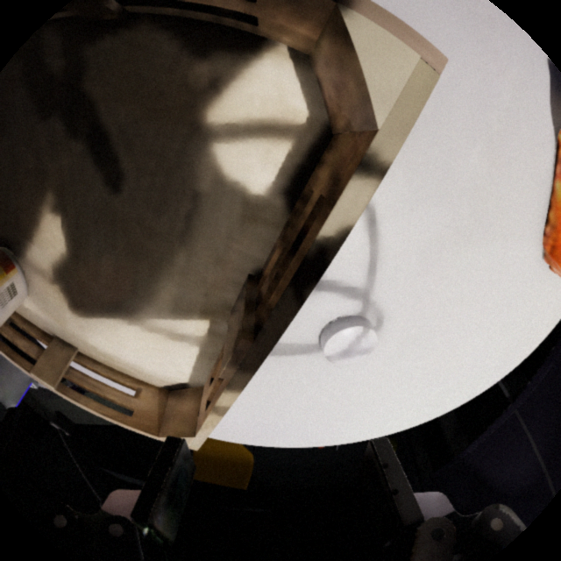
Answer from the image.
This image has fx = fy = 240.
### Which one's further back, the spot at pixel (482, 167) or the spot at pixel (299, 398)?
spot at pixel (299, 398)

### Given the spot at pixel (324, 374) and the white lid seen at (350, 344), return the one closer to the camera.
white lid seen at (350, 344)

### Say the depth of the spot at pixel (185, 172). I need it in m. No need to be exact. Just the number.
0.10

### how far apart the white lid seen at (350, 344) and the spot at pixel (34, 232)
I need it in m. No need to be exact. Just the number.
0.24

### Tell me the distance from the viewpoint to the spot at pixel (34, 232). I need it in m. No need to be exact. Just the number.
0.10

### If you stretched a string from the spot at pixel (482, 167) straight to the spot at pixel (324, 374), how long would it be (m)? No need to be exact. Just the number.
0.20

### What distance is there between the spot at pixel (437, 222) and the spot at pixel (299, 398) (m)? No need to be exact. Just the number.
0.19

